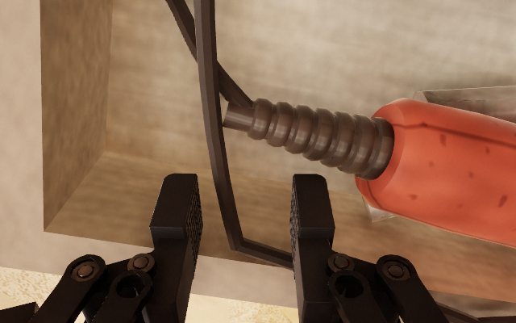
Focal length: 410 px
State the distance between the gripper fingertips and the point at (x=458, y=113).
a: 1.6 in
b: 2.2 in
b: 2.2 in
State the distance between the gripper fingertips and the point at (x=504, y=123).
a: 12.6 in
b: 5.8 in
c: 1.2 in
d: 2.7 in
d: 2.7 in
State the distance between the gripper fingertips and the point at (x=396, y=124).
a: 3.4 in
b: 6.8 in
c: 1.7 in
c: 1.7 in
